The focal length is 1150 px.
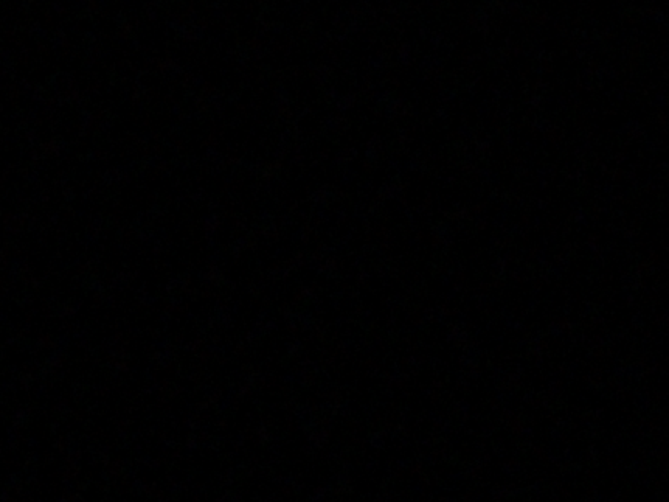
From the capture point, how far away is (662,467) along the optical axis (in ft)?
0.656

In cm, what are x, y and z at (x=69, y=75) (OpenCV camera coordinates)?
(-7.5, -5.0, 34.8)

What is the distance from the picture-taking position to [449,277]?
9.15 inches

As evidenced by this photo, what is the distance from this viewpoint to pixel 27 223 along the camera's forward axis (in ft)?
1.397

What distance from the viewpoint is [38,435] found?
0.522m

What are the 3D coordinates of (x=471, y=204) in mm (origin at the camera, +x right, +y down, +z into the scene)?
(26, -9, 219)

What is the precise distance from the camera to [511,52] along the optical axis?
0.196 metres

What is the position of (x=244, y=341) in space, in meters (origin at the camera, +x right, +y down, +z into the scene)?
(-0.024, 0.025, 0.319)

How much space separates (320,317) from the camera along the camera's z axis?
281mm

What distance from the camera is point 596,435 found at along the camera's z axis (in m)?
0.212

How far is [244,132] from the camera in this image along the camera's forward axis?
0.278 m

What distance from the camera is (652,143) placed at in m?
0.177
